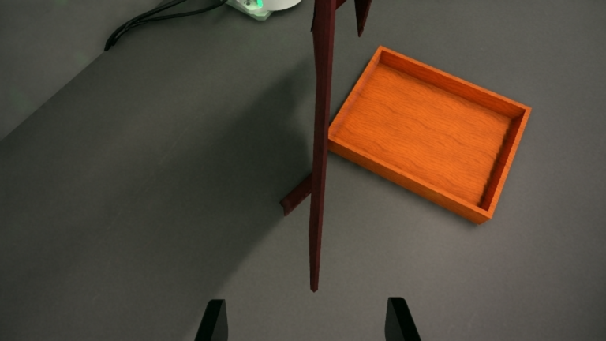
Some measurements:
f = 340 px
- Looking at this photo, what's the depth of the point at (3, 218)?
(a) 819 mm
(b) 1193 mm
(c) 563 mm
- c
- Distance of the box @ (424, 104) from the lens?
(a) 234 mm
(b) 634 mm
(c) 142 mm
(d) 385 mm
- b
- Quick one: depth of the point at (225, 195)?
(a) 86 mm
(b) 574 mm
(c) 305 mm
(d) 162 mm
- b
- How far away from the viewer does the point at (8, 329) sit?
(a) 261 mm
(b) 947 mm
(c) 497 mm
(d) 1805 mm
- c
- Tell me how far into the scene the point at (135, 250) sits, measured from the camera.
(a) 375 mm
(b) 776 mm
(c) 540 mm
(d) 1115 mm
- c
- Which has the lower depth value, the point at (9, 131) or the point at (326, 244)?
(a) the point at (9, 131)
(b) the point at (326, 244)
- b
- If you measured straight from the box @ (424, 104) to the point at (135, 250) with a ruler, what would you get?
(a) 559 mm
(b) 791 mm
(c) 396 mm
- a
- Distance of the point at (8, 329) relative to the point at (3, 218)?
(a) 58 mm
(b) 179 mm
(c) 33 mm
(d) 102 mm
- b
